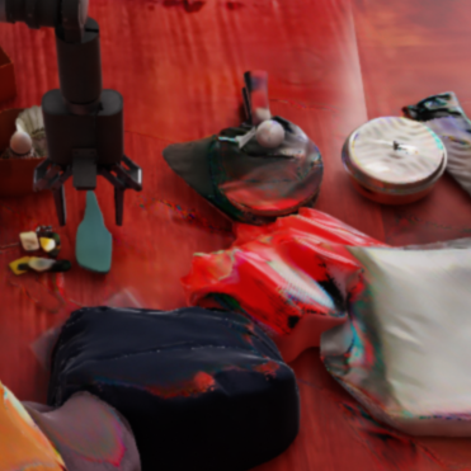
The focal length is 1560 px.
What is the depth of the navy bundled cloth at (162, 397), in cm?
178.8
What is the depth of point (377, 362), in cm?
185.6
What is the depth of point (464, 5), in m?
2.342
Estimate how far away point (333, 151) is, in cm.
212.6
